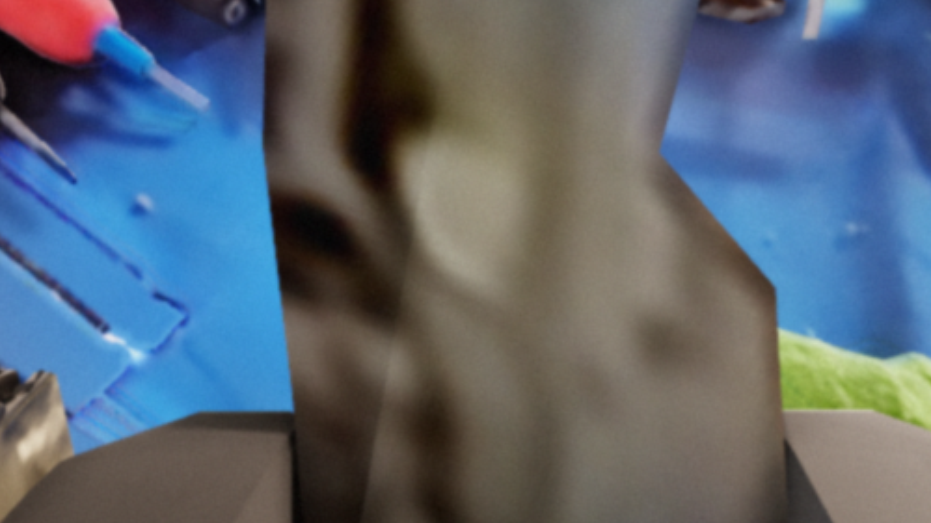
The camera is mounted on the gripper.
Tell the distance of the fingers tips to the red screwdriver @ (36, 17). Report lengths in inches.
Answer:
The red screwdriver @ (36, 17) lies roughly 10.1 inches from the fingertips.
